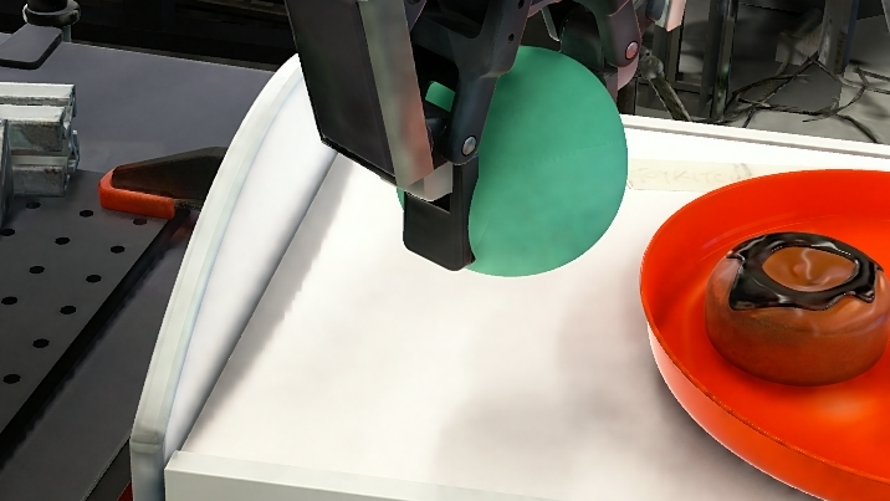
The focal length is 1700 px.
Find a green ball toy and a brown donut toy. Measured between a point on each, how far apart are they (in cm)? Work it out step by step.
Green ball toy: pixel (530, 195), depth ≈ 44.6 cm
Brown donut toy: pixel (770, 291), depth ≈ 51.7 cm
Offset in the image plane ≈ 7.6 cm
Depth offset = 51.7 - 44.6 = 7.1 cm
Straight-line distance = sqrt(offset in the image plane^2 + depth offset^2) = sqrt(7.6^2 + 7.1^2) = 10.4 cm
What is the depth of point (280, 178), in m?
0.560
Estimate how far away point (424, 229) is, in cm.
45.8
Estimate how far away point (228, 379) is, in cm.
50.3
